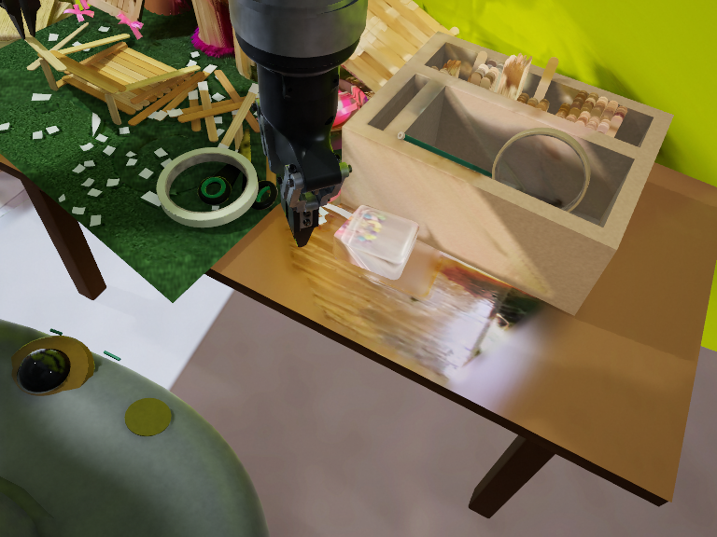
For the clear bead box at (x=361, y=237) and the taped stick at (x=233, y=130), which is farther from the camera?
Answer:
the taped stick
What distance separates the wooden stick bench at (x=121, y=81) from the white tape roll at (x=251, y=186)? Measure in m.
Answer:
about 0.236 m
Length of the straight line joining the clear bead box at (x=361, y=237) and the taped stick at (x=233, y=130)? Measure in m.
Answer:
about 0.207 m
How much distance separates the camera from the wooden stick bench at (x=121, y=81)? Measure in m.
Answer:
about 0.673 m
What is the depth value of pixel (x=274, y=199)? Measure in m.
Answer:
about 0.585 m
What depth would a depth sensor at the camera report for the white tape roll at (x=251, y=186)? Measure in m.
Answer:
about 0.573 m
